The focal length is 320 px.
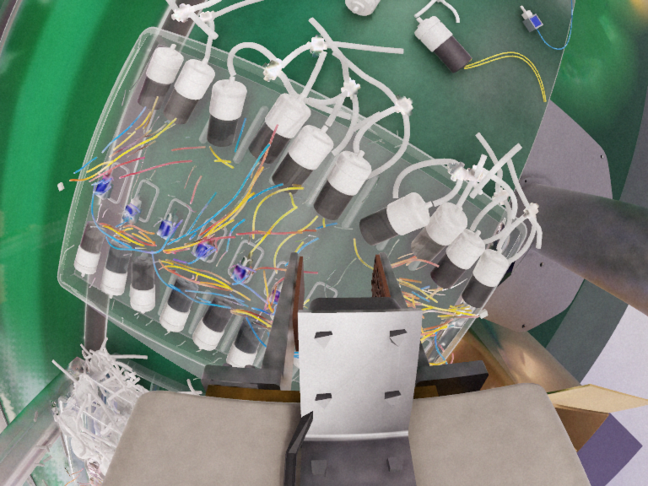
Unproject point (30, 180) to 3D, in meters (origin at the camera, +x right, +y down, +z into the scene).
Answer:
(-0.371, -0.080, 0.273)

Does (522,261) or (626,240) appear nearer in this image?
(626,240)

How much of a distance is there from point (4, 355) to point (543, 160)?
1.241m

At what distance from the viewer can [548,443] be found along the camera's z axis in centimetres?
6.1

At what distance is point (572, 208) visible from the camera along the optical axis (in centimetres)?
44.3

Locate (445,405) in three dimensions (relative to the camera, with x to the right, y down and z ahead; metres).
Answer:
(0.036, 0.047, 0.079)

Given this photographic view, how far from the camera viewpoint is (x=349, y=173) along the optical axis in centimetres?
22.4

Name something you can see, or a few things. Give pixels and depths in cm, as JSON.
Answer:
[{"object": "cylinder", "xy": [115, 263], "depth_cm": 26.7}]

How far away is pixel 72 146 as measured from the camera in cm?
26.5

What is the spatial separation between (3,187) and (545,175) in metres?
1.054

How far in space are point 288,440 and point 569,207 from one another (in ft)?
1.983

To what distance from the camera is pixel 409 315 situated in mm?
66

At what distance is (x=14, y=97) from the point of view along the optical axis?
0.242 m

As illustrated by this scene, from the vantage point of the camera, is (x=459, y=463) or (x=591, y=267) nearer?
(x=459, y=463)

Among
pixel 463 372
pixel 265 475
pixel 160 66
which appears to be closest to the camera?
pixel 265 475

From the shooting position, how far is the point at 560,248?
0.466m

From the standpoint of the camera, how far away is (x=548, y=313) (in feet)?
2.398

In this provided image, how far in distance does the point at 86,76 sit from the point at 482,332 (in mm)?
971
